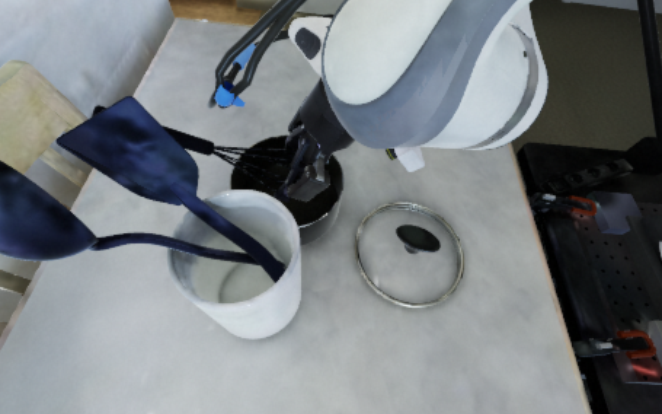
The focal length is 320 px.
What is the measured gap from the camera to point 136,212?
0.51 metres

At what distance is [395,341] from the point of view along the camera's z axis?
444 millimetres

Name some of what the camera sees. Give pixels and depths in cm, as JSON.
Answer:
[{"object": "dark spatula", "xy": [121, 149], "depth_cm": 25.9}, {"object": "glass lid", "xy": [419, 257], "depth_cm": 47.6}, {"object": "black wire whisk", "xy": [204, 146], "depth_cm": 38.6}]

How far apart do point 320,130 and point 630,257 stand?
565mm

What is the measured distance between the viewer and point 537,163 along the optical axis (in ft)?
2.13

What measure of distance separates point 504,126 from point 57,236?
0.30 meters

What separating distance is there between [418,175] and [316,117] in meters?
0.30

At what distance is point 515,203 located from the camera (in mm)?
570

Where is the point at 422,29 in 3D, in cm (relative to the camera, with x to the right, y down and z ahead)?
(4.2, -8.2, 14.7)

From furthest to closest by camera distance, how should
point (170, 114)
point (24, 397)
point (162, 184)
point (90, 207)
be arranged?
point (170, 114)
point (90, 207)
point (24, 397)
point (162, 184)

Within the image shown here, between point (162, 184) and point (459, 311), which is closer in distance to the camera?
point (162, 184)

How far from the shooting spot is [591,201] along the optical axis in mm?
561

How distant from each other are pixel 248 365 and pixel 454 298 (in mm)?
302

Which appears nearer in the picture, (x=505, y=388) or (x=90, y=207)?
(x=505, y=388)

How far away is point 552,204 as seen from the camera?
56.4cm

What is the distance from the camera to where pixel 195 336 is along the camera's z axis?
43.3 cm

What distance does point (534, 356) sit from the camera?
44.6cm

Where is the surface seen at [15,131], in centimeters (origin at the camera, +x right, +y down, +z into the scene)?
(-44.7, -10.7, 46.6)
